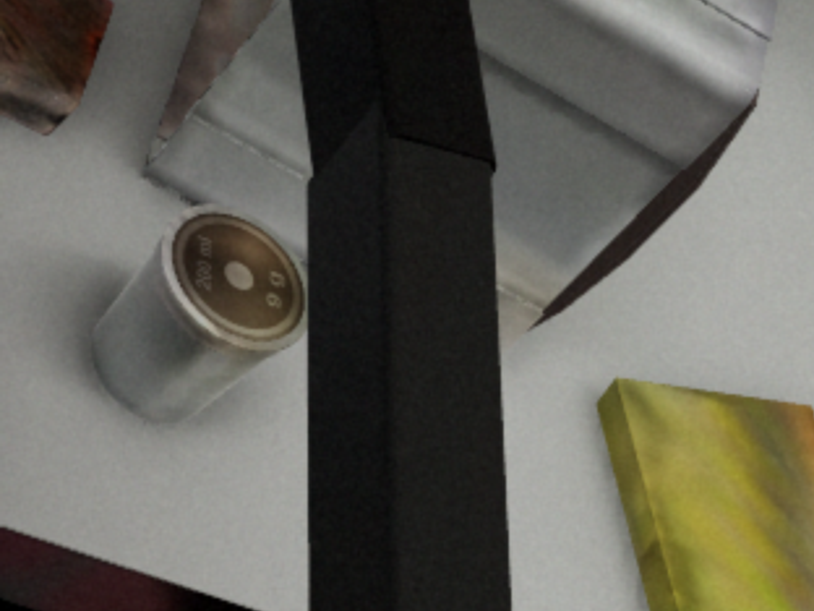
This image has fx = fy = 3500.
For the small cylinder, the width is 39 millimetres.
